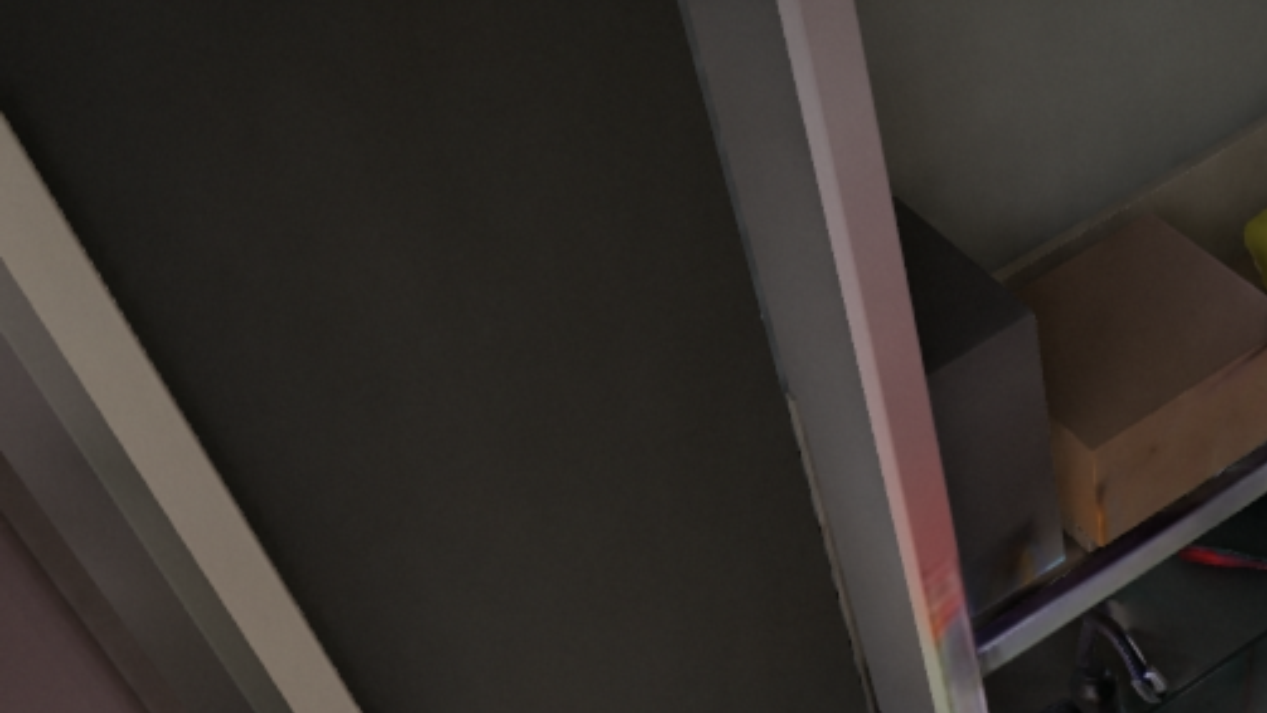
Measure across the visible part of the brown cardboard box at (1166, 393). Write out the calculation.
True size ≈ 20.3 cm
Edges: (1078, 254), (1216, 471)
Apparent size = √((1216 - 1078)² + (471 - 254)²) = 257 px
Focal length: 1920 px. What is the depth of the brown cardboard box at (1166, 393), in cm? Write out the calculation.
Depth = focal length × true size / apparent size = 1920 × 20.3 / 257 = 151.7 cm
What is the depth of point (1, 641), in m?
0.265
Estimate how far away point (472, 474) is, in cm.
135.7
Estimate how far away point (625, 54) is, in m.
1.225
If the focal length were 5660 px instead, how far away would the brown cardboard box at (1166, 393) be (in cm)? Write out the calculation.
Depth = focal length × true size / apparent size = 5660 × 20.3 / 257 = 447.1 cm
